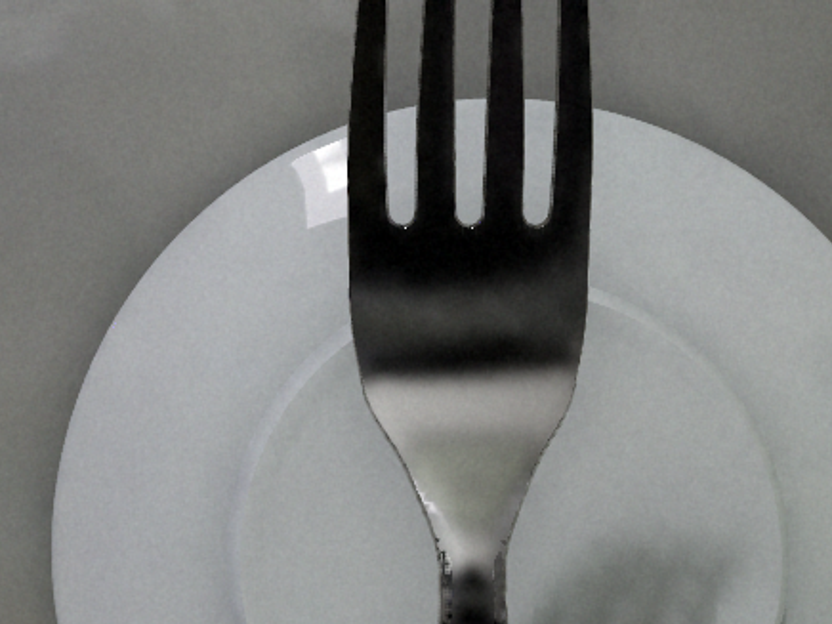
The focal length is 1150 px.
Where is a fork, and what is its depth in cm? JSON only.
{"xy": [453, 298], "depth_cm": 11.8}
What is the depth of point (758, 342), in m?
0.17
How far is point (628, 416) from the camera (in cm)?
16.5
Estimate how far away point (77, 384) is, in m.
0.18
